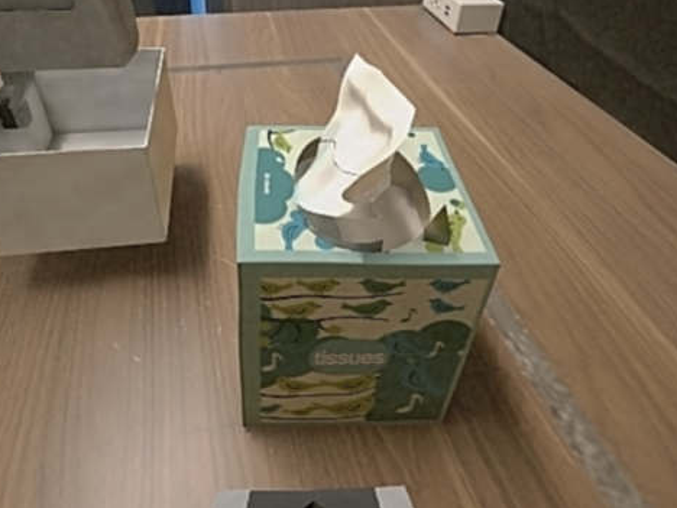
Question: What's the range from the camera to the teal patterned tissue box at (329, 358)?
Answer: ~9.9 inches

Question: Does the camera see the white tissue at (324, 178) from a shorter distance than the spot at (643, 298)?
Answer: Yes

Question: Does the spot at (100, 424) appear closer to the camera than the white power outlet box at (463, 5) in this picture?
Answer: Yes

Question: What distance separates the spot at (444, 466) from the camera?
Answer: ~11.2 inches

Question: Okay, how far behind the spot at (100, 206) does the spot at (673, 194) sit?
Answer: ~6.5 inches

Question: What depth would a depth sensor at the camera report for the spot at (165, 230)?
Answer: ~13.6 inches

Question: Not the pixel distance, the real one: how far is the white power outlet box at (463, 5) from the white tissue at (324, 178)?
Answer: ~24.7 inches

